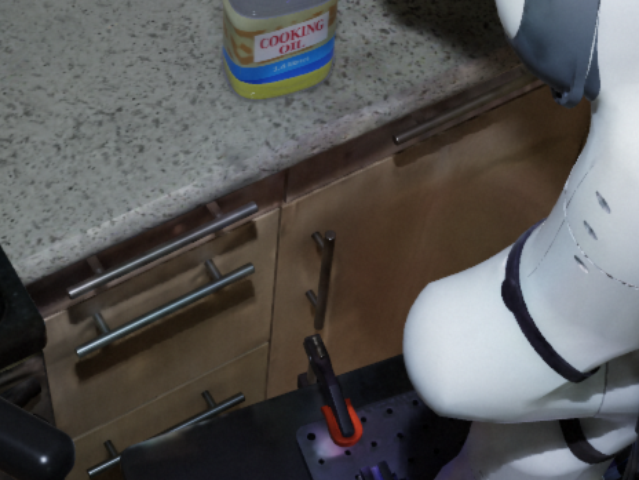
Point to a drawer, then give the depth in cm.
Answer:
(216,287), 181.9 cm

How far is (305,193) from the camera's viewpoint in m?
1.83

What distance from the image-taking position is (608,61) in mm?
982

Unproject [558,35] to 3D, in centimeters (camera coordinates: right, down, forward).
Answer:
(13.0, -11.2, 97.3)

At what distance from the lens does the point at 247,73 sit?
165.2 centimetres

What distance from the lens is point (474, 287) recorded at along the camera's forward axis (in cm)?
120.4

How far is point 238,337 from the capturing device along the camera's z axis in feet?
6.64

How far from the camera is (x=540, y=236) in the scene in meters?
1.15

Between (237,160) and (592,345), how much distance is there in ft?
1.96

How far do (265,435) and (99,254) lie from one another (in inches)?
9.64

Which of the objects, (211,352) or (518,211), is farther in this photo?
(518,211)

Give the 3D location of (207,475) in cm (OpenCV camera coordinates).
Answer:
(-10.0, 20.8, 158.7)

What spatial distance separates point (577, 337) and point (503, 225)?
104.4cm

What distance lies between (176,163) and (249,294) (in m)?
0.33

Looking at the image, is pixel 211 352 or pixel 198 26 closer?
pixel 198 26

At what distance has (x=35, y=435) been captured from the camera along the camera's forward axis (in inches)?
37.72

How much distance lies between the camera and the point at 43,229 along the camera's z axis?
5.285 feet

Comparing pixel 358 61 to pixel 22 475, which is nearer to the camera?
pixel 22 475
